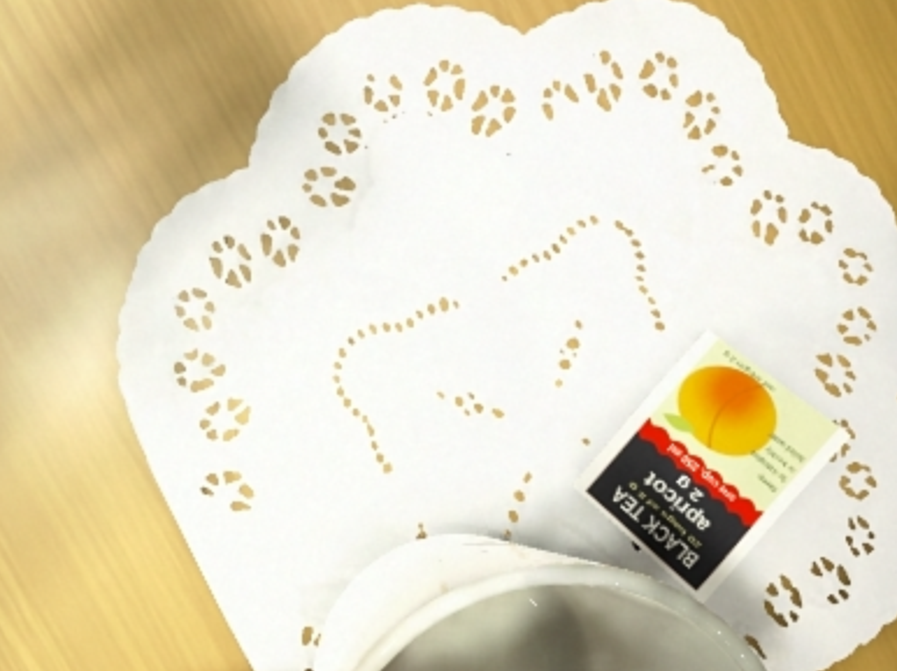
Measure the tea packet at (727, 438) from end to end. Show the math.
Physical size ≈ 6.4 cm
Edges: (636, 543), (778, 382)
Size in the image = sqrt((778 - 636)^2 + (543 - 382)^2) = 215 px
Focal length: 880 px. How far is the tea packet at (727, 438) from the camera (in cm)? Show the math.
Depth = focal length * physical size / size in the image = 880 * 6.4 / 215 = 26.2 cm
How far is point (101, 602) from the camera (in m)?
0.247
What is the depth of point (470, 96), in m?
0.250
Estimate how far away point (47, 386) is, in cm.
24.3
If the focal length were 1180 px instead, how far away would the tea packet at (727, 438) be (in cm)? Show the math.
Depth = focal length * physical size / size in the image = 1180 * 6.4 / 215 = 35.1 cm
